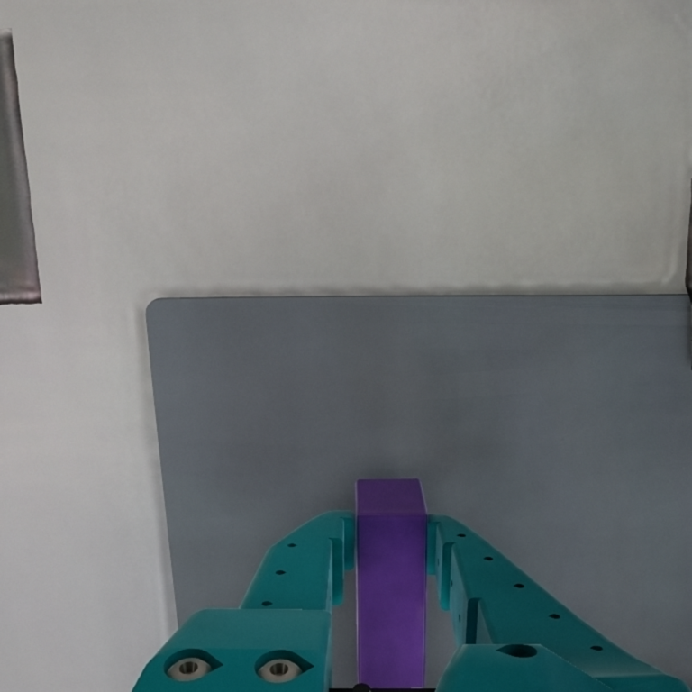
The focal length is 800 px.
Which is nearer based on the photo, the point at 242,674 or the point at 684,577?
the point at 242,674

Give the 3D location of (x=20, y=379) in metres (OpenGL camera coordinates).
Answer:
(-0.075, -0.008, -0.183)

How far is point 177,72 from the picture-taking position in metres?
0.167

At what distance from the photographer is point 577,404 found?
7.22 inches

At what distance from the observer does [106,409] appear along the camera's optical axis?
18.5cm

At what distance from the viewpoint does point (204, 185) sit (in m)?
0.172

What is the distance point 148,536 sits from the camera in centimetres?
19.3

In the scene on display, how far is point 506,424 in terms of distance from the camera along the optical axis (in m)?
0.185

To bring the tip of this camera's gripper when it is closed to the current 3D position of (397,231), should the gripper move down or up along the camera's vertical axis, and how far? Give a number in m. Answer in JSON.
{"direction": "up", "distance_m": 0.062}

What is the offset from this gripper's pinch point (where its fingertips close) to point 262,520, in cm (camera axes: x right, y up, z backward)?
(-2.0, -0.5, -2.4)

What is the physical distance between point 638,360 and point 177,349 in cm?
10.5

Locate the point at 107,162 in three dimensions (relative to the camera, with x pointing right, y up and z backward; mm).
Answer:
(-51, 39, -171)

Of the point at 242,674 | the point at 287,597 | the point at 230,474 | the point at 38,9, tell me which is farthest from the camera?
the point at 230,474

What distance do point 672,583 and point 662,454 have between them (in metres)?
0.034

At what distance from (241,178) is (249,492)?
73 mm

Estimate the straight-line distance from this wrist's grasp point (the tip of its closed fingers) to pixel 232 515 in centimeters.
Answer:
3.6

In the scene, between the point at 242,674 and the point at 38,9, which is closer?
the point at 242,674

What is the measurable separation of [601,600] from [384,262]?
0.100 m

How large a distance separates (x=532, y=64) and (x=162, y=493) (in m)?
0.128

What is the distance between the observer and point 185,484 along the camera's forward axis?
7.41 inches

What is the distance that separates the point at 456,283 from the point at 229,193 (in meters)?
0.054

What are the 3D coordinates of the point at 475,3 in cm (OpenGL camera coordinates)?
(2.7, 7.0, -16.3)

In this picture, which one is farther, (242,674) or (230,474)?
(230,474)

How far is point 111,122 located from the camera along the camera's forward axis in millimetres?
169

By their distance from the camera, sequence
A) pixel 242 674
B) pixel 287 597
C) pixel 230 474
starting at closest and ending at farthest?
pixel 242 674 → pixel 287 597 → pixel 230 474

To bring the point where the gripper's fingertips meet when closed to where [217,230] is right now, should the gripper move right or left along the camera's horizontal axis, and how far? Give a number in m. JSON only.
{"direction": "left", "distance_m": 0.028}

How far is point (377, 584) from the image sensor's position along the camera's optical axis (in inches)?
6.21
